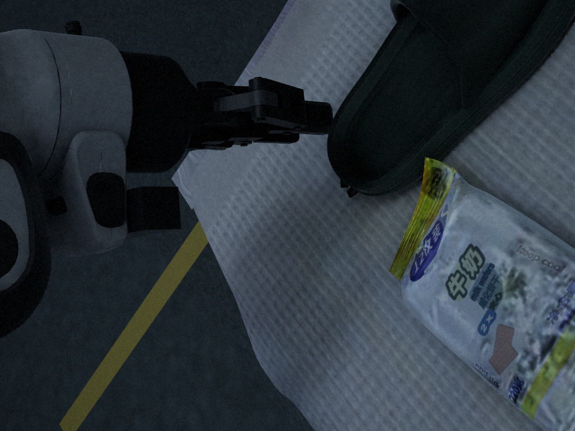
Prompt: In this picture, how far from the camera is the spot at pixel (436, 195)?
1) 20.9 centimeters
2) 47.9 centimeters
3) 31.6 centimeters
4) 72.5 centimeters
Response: 4

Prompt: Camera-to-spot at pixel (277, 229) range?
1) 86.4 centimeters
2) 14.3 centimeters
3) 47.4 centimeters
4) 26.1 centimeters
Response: 1

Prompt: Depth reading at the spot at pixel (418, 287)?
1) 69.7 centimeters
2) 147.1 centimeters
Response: 1

